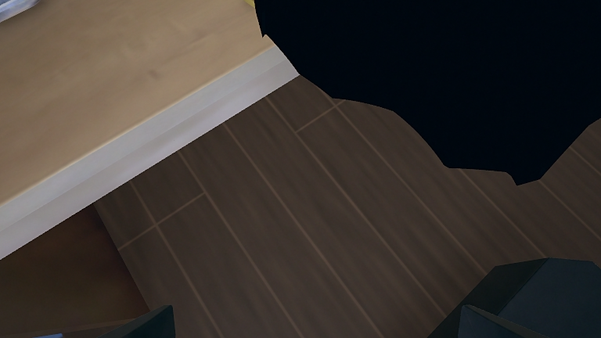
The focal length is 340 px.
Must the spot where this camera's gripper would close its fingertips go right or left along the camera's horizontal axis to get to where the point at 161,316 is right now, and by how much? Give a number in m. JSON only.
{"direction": "left", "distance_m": 0.049}

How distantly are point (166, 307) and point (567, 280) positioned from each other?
83.2 centimetres

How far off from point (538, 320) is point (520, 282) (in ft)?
0.241

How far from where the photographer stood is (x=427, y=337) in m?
0.826

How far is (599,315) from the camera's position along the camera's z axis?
65.5 centimetres

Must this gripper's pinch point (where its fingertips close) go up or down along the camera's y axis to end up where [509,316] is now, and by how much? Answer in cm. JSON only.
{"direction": "down", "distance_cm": 23.4}

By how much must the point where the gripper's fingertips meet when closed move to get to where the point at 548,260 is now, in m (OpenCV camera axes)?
(0.505, 0.135, 0.576)

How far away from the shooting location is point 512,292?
689mm

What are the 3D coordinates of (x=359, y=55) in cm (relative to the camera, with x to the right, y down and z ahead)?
(0.3, -0.6, 1.9)

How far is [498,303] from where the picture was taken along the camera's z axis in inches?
27.39

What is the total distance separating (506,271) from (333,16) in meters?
0.954

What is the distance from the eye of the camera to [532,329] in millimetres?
647

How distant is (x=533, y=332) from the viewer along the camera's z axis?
0.088m

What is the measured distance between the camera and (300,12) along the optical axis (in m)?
0.018

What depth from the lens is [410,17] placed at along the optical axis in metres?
0.019

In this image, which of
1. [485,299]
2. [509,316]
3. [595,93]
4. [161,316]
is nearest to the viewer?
[595,93]

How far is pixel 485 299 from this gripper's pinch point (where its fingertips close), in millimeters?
799

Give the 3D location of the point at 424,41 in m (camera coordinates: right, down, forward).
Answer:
(0.007, -0.007, 0.019)

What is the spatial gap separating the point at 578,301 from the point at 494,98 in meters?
0.882

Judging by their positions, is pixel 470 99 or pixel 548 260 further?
pixel 548 260

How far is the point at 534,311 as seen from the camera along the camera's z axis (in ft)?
2.158

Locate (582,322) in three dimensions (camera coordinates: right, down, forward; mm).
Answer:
(545, 297, 651)

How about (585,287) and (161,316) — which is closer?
(161,316)

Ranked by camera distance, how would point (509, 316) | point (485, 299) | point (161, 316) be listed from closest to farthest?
point (161, 316) < point (509, 316) < point (485, 299)

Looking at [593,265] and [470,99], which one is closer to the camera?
[470,99]
